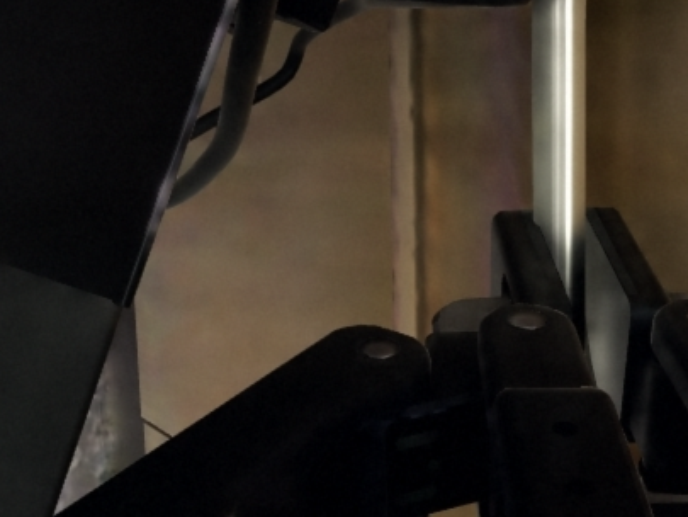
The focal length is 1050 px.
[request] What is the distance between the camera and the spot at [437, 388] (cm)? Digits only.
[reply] 12.4
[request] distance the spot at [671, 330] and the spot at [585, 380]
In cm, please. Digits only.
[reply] 1.7
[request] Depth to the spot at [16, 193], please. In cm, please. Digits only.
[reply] 11.9
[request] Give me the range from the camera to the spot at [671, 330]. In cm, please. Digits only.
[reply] 12.3
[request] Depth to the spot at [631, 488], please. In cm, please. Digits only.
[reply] 8.9
